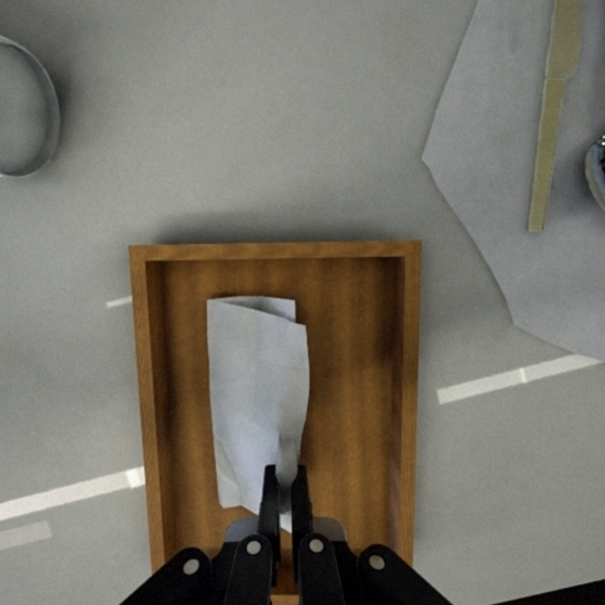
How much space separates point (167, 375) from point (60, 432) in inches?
3.36

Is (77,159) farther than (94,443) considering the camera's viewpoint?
No

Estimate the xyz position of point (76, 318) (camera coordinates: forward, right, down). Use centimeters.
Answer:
(17.6, -14.0, 0.9)

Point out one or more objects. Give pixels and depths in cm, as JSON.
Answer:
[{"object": "napkin", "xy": [269, 375], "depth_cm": 15.5}, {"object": "wooden tray wall", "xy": [407, 363], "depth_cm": 16.1}, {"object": "plastic knife", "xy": [550, 110], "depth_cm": 16.4}]

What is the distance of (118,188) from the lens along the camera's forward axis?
0.539ft

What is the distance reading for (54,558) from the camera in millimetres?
201

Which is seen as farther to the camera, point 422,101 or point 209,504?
point 209,504

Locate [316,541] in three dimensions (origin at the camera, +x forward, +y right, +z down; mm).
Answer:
(103, 4, 78)

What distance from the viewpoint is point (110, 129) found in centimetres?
15.9

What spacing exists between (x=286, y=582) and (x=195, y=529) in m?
0.063

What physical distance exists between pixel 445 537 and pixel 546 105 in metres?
0.268

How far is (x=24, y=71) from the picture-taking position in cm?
13.1

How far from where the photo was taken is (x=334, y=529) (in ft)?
0.376

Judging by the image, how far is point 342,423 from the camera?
0.604 feet

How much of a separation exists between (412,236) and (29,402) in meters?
0.259

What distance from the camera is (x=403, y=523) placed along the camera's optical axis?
17.6cm

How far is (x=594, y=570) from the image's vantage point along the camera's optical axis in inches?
8.47
